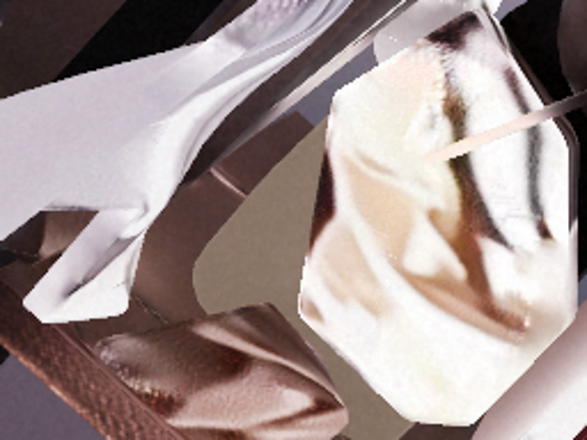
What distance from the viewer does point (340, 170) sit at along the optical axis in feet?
6.866

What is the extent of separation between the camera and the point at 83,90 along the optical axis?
175.5 cm

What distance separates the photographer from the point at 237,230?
211.8 centimetres

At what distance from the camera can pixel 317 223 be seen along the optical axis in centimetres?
207.5

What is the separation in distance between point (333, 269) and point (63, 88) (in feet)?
1.062

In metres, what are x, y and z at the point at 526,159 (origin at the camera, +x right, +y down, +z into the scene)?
(0.106, -0.028, 2.109)

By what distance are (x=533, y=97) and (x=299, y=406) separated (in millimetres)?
214

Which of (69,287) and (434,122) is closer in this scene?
(69,287)

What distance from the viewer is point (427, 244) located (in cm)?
209.2

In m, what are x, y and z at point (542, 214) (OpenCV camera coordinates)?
(0.113, -0.003, 2.103)

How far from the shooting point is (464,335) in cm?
208.6

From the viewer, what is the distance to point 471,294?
6.857ft

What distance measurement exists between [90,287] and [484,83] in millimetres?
305

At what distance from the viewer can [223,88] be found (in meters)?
1.834

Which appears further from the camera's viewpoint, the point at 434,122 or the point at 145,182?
the point at 434,122

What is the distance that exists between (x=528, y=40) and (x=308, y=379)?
0.893 ft
